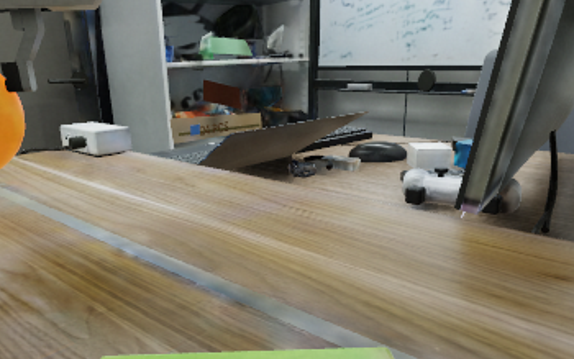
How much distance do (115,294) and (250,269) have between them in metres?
0.106

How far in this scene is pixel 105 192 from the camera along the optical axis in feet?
2.034

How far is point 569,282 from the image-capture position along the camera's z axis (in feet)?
1.183

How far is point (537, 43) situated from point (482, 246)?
0.721 ft

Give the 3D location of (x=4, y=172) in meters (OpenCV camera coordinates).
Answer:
(-0.451, -0.006, 0.743)

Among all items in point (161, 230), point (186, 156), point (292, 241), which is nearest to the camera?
point (292, 241)

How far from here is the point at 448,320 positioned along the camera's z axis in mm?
308

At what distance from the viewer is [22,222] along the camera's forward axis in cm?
50.7

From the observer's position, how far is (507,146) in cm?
55.7

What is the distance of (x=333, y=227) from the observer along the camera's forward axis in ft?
1.582

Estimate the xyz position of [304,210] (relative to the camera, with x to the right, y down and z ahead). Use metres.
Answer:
(0.017, 0.038, 0.535)

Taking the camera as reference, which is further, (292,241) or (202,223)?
(202,223)

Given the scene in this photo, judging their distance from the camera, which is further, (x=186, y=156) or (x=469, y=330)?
(x=186, y=156)

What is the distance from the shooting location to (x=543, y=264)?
0.392 m

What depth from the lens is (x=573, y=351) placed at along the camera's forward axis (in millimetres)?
275

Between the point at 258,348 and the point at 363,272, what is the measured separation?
5.11 inches

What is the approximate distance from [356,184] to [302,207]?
326mm
